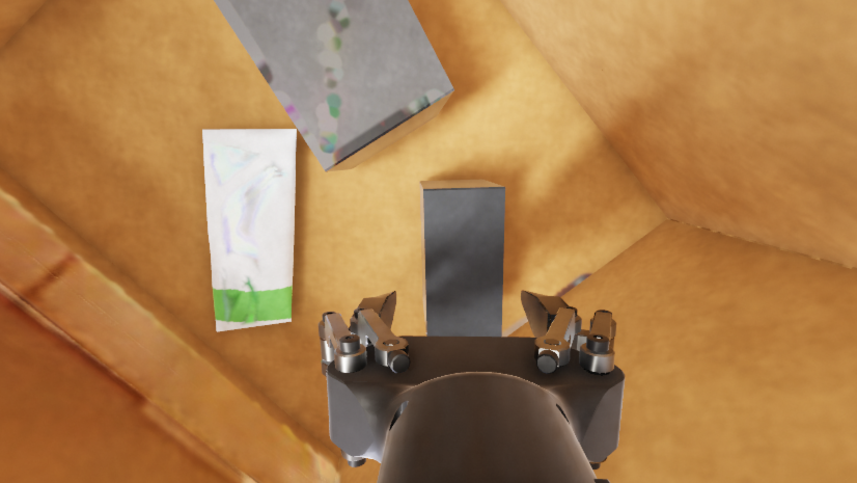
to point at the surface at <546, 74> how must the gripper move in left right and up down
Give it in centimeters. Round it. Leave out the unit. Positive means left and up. [-6, +14]
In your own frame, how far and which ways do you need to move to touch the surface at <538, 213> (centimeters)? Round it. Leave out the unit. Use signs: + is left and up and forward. [-6, +4, +7]
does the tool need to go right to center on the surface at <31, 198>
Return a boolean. False
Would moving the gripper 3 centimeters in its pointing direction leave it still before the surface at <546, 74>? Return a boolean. True
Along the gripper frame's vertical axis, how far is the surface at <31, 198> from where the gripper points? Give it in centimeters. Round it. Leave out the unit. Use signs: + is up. +6
